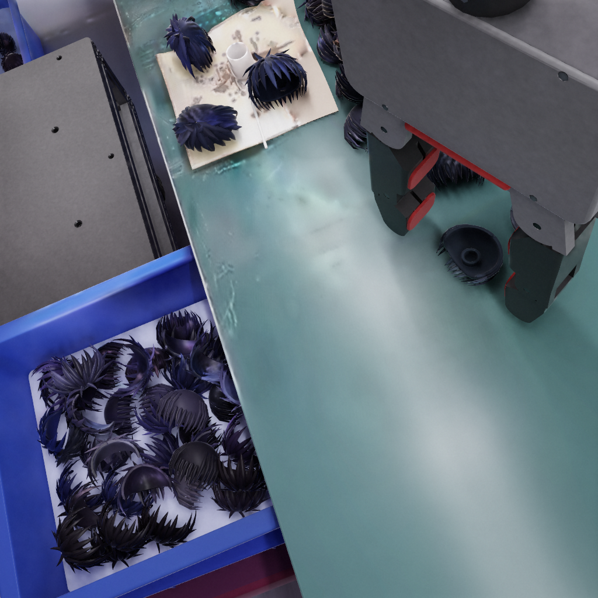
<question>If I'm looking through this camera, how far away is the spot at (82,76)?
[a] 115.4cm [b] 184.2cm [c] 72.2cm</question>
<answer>[a] 115.4cm</answer>
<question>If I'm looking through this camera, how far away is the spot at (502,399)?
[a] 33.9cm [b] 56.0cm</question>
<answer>[b] 56.0cm</answer>
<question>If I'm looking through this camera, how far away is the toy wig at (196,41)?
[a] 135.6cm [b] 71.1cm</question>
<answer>[b] 71.1cm</answer>
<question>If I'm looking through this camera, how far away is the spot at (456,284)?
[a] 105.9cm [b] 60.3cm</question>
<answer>[b] 60.3cm</answer>
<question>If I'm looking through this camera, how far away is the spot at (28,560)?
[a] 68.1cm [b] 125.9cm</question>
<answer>[a] 68.1cm</answer>
